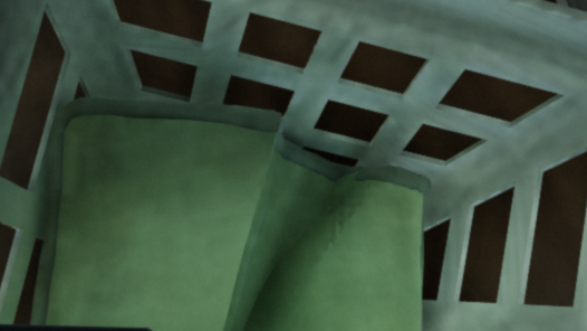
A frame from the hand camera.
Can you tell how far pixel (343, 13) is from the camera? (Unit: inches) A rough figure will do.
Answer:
5
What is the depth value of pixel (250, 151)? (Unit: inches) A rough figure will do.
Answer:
5
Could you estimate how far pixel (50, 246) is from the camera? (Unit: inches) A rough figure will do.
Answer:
6
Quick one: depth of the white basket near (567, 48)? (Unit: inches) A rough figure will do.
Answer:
5
